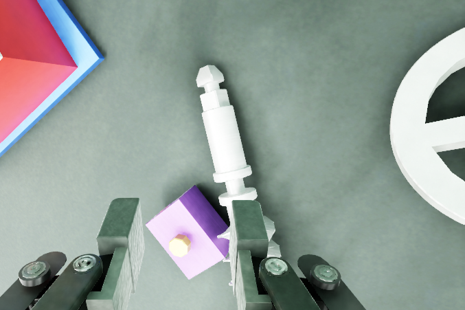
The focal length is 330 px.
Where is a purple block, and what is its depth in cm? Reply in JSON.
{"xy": [187, 241], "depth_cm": 14.8}
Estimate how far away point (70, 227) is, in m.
0.207
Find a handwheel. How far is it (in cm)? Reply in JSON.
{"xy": [406, 148], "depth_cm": 10.8}
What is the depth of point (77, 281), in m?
0.066
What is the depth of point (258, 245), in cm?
7.8
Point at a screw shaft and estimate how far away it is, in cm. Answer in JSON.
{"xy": [226, 152], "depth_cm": 14.0}
